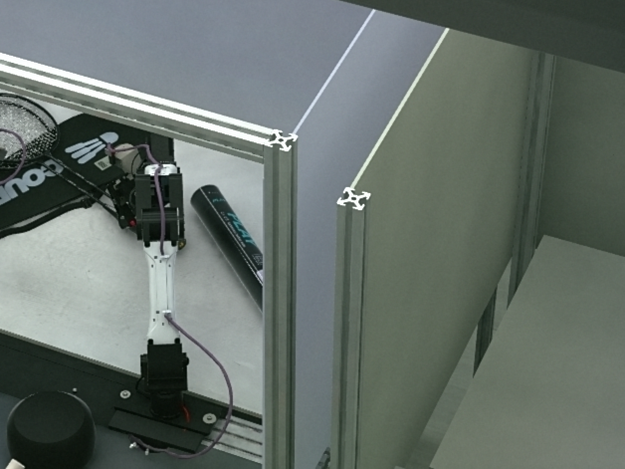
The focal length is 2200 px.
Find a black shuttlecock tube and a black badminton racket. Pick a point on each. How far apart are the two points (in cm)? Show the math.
Black shuttlecock tube: pixel (238, 252), depth ≈ 447.6 cm
Black badminton racket: pixel (21, 98), depth ≈ 491.1 cm
Offset across the image ≈ 59.4 cm
Depth offset = 491.1 − 447.6 = 43.5 cm
Total distance = √(offset across the image² + depth offset²) = √(59.4² + 43.5²) = 73.6 cm
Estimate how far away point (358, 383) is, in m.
3.53
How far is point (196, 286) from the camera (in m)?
4.49
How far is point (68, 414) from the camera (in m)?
4.11
